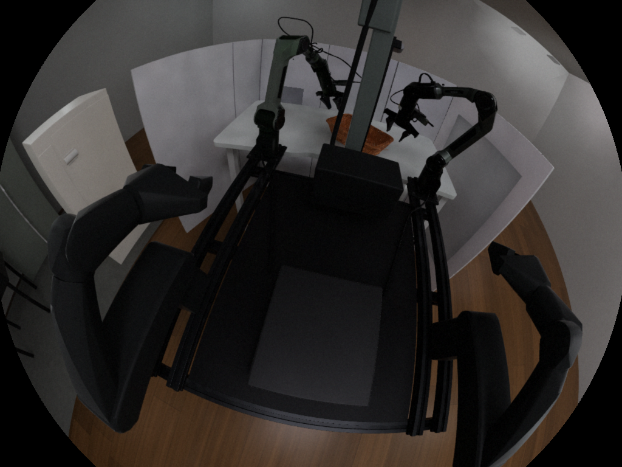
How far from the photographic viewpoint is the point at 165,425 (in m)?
0.672

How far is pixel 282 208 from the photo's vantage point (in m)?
0.650

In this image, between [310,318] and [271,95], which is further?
[271,95]

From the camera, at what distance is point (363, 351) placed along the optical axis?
375mm

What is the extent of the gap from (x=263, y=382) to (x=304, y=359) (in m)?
0.086

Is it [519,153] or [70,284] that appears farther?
[519,153]

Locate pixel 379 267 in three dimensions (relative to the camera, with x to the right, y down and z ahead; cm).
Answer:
(18.6, 9.2, 57.2)

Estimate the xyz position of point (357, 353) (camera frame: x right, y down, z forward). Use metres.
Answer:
(0.089, 0.231, 0.371)

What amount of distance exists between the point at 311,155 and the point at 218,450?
157.3cm

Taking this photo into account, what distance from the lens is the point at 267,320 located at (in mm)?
391

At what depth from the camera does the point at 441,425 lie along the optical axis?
30.6 cm

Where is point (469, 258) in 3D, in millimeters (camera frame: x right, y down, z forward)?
(913, 145, 1020)

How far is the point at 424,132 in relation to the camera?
47.86 inches

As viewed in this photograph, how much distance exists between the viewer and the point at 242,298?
47.7 cm

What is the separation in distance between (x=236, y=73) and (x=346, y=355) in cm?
142.0

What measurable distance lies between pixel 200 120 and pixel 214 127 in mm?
119

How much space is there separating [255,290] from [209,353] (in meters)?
0.185

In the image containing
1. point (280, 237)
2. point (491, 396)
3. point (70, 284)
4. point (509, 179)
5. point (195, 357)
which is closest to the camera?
point (70, 284)

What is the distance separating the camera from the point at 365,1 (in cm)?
25.5

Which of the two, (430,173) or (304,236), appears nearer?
(304,236)

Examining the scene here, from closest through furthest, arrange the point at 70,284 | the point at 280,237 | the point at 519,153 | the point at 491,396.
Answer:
the point at 70,284 < the point at 491,396 < the point at 280,237 < the point at 519,153

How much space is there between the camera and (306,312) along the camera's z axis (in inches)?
16.15

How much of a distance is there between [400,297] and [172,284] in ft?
1.700
